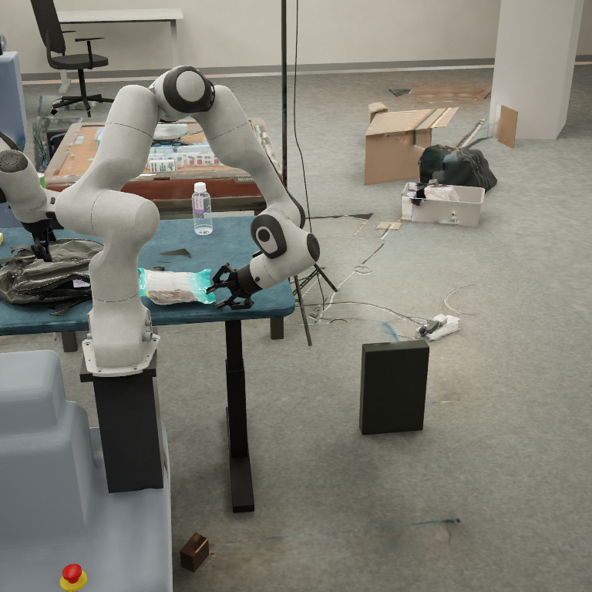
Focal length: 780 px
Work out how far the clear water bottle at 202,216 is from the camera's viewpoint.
The depth is 8.3 ft.
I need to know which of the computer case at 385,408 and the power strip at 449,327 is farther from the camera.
The power strip is deeper.
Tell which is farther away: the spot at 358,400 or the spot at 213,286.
The spot at 358,400 is more distant.
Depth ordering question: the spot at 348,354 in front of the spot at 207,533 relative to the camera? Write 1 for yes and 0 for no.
0
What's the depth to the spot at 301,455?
That's 9.1 ft.
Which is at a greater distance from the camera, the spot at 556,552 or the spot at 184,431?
The spot at 184,431 is further.
